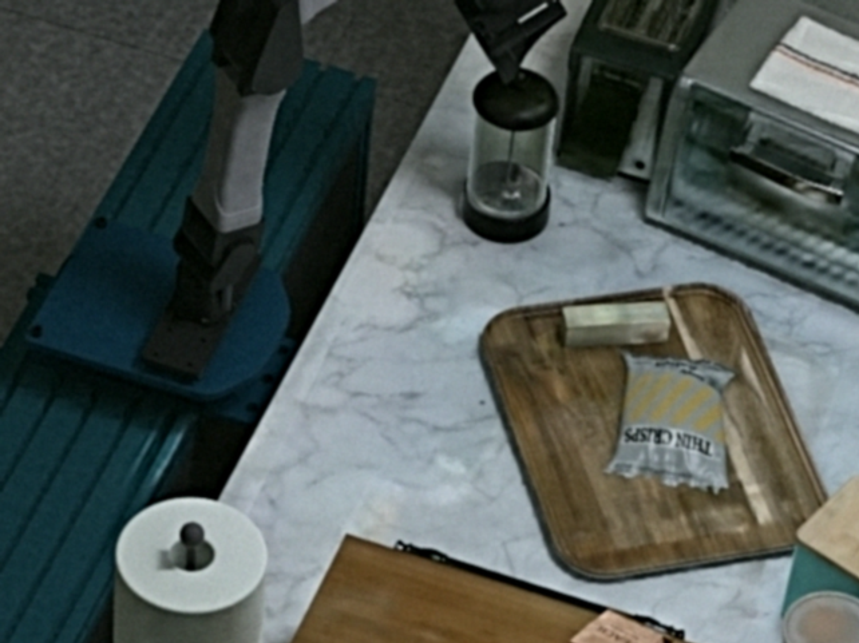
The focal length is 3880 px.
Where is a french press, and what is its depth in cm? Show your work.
Pixel: (495, 104)
Edge pixels: (472, 98), (558, 98)
Size in pixels = 558 - 472 = 86 px
Real size ≈ 9.7 cm
Depth = focal length * real size / size in pixels = 3880 * 9.7 / 86 = 437.6 cm
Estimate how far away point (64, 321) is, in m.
4.291
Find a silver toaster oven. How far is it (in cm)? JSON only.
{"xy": [810, 189], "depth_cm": 432.5}
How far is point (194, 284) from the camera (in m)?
4.241
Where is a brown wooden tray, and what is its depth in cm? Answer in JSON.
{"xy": [621, 524], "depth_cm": 417.1}
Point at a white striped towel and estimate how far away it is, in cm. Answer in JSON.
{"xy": [840, 68], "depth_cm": 439.1}
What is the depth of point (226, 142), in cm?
411.3
